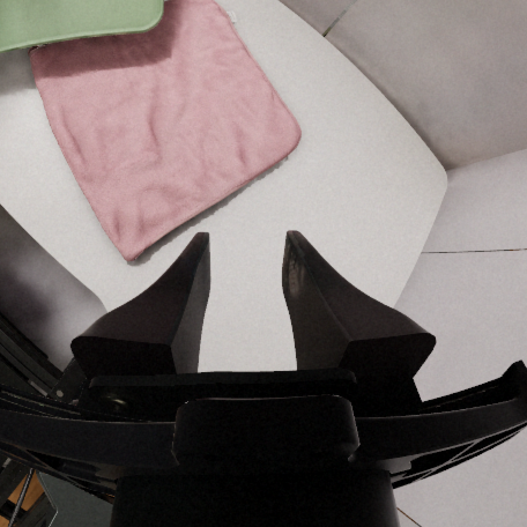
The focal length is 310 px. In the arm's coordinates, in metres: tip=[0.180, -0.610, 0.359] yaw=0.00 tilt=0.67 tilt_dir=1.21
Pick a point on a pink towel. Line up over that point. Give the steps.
Pink towel: pixel (111, 105)
Spot straight below the gripper: (182, 250)
Gap right in the picture ≈ -0.110 m
Gap up in the picture ≈ 0.192 m
Picture right, in the arm's axes = (cos(yaw), sin(yaw)) = (cos(0.00), sin(0.00)) = (1.000, 0.000)
Picture up, in the arm's axes = (-sin(yaw), cos(yaw)) = (0.000, 1.000)
Move = gap right × picture right + gap up × picture up = -0.110 × (1.000, 0.000) + 0.192 × (0.000, 1.000) = (-0.110, 0.192) m
Goal = tip + move = (0.180, -0.610) + (-0.110, 0.192) = (0.070, -0.418) m
Distance to move = √((-0.110)² + 0.192²) = 0.221 m
Lined up to begin with (within 0.02 m)? 0.221 ≥ 0.02, so no
